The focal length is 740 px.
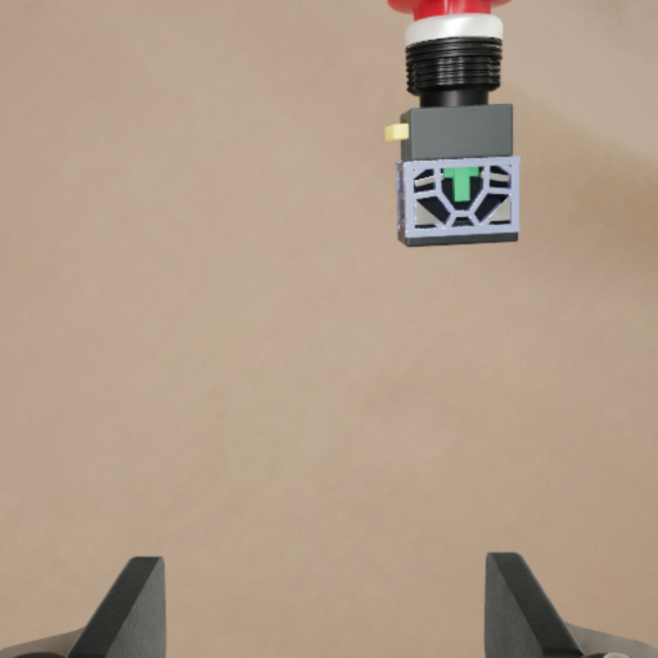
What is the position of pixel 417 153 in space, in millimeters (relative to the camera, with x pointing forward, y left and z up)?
(221, -26, 52)

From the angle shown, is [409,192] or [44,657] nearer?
[44,657]

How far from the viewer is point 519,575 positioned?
12.5cm

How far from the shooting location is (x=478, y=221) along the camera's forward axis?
0.742ft

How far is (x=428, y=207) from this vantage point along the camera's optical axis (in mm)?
228

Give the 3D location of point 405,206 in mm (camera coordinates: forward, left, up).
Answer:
(226, -23, 37)

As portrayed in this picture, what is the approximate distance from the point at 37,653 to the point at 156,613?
3.6 cm

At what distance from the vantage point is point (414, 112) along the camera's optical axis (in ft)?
0.72

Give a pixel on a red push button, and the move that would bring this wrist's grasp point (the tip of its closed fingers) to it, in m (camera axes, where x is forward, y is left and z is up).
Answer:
[444,160], offset (0.078, -0.035, 0.102)

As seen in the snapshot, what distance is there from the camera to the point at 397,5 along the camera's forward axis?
22.2 cm

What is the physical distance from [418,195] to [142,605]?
14.5 centimetres

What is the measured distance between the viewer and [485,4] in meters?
0.22

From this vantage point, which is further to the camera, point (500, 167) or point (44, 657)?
point (500, 167)

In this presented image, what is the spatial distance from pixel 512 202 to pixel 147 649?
0.16 meters

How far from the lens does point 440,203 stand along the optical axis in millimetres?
228

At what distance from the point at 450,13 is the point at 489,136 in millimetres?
37

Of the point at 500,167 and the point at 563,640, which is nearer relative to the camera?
the point at 563,640

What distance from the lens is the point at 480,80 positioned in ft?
0.71
